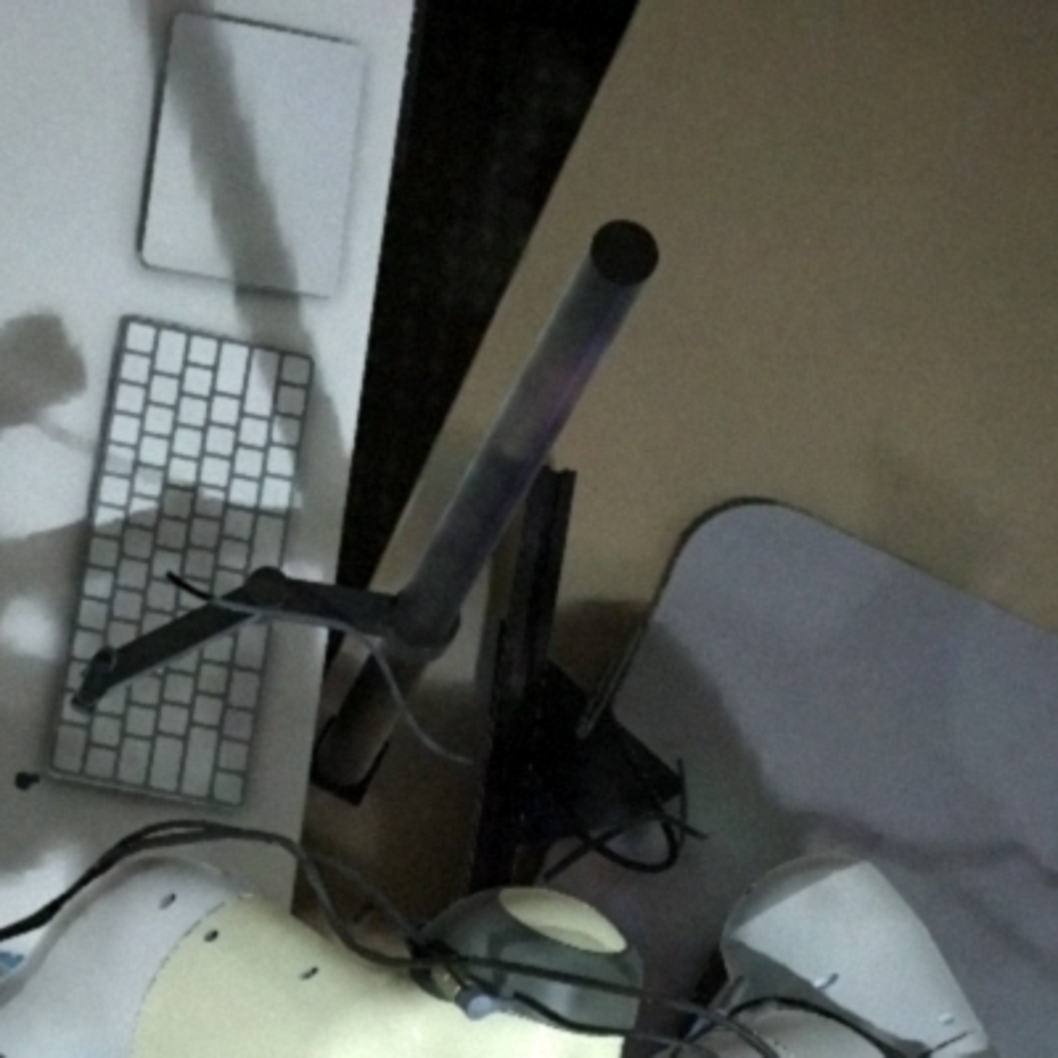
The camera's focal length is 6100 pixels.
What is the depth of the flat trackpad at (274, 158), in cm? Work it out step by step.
True size ≈ 11.5 cm
Edge pixels: (156, 142), (349, 169)
Size in pixels = √((349 - 156)² + (169 - 142)²) = 195 px
Depth = focal length × true size / size in pixels = 6100 × 11.5 / 195 = 359.7 cm
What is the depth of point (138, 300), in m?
3.547
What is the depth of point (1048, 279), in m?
3.835
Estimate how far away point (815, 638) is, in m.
3.728
